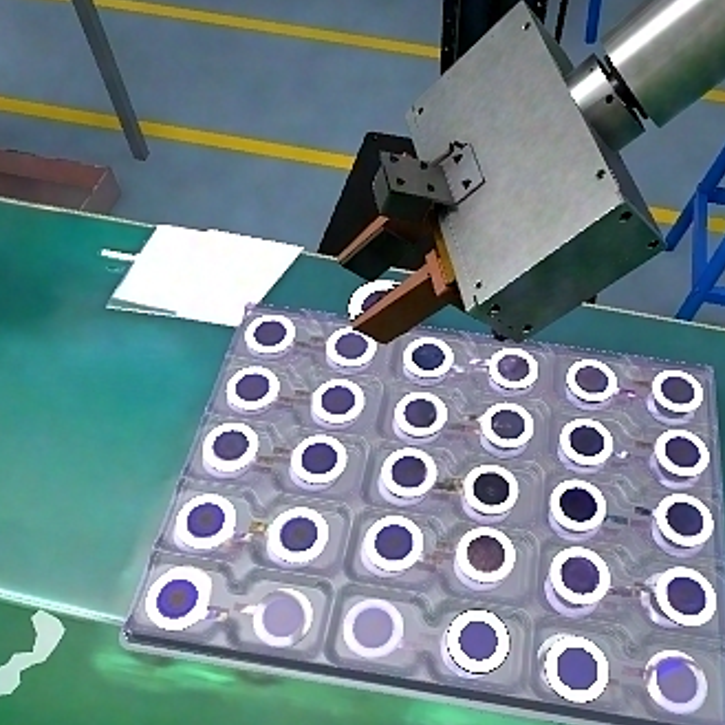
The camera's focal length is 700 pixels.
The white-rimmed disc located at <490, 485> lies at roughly 52.7 cm from the camera.
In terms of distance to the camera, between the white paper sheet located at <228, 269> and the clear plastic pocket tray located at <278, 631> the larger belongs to the white paper sheet.
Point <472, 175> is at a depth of 34.0 cm.
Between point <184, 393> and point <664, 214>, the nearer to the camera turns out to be point <184, 393>.
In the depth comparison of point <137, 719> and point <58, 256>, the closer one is point <137, 719>.
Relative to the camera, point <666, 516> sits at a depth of 50.3 cm.
